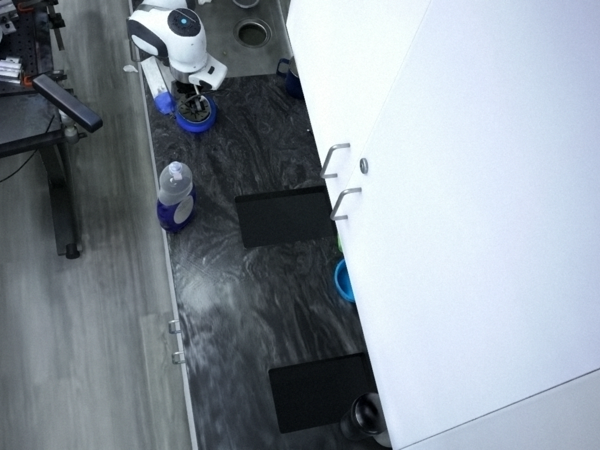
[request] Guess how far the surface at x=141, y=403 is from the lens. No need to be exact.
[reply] around 234 centimetres
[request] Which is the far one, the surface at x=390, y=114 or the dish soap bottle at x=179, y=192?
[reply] the dish soap bottle at x=179, y=192
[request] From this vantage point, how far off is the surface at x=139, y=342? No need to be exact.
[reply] around 243 centimetres
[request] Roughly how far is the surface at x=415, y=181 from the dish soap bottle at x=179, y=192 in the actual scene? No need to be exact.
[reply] around 75 centimetres
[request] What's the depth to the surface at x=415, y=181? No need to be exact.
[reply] around 85 centimetres
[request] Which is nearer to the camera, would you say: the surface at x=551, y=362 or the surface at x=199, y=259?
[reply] the surface at x=551, y=362
